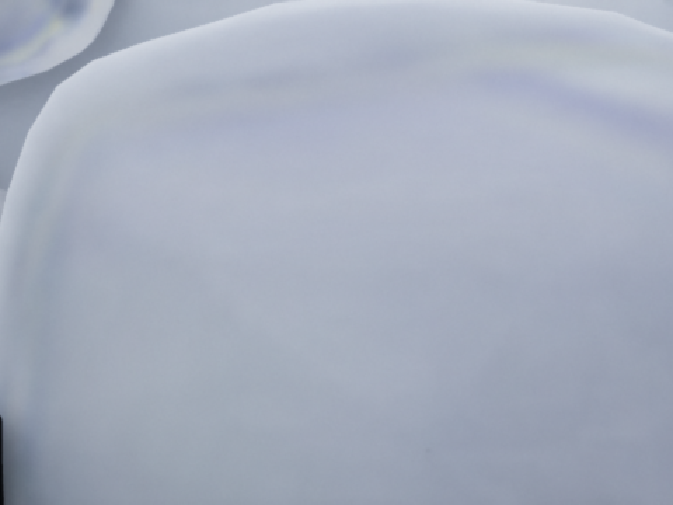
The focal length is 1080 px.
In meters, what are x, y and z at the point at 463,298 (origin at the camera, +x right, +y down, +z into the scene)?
(0.011, 0.004, 0.094)

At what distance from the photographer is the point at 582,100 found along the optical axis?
0.10 m

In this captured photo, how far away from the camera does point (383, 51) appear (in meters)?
0.10

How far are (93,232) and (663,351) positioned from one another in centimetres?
5.2

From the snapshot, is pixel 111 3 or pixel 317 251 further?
pixel 111 3

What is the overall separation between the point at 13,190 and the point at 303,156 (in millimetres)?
31

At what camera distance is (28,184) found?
10.6cm

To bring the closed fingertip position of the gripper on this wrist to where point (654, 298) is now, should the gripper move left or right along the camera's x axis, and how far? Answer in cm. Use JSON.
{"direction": "right", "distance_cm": 1.9}

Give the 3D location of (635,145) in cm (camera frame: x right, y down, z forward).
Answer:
(2.7, -1.0, 9.6)

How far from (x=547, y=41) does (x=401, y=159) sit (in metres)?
0.02

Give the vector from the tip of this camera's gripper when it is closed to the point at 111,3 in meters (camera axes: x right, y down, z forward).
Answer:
(-0.084, -0.101, 0.253)

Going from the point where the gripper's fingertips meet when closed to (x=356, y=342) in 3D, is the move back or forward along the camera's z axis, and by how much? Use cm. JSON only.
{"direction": "back", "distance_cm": 1.9}

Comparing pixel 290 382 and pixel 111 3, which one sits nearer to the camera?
pixel 290 382

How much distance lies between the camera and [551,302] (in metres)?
0.09

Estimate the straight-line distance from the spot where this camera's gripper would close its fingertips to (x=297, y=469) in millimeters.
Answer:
23

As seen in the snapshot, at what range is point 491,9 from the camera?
0.346 ft

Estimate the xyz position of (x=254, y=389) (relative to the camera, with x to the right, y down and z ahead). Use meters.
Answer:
(-0.007, 0.012, 0.095)

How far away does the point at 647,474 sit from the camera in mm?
93

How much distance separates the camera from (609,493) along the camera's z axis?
0.09 meters

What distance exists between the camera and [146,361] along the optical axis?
97 mm

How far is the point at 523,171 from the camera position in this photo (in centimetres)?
9.5

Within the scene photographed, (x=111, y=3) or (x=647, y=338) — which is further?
(x=111, y=3)

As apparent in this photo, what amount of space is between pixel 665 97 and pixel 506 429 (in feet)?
0.11
